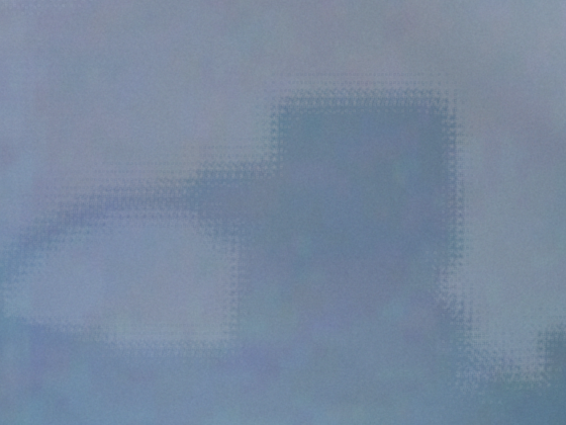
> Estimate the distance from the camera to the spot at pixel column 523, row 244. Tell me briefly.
It's 70mm away.
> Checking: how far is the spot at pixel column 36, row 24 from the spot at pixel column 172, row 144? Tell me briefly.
Roughly 18mm.
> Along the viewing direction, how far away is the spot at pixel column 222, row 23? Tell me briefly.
Its depth is about 72mm.
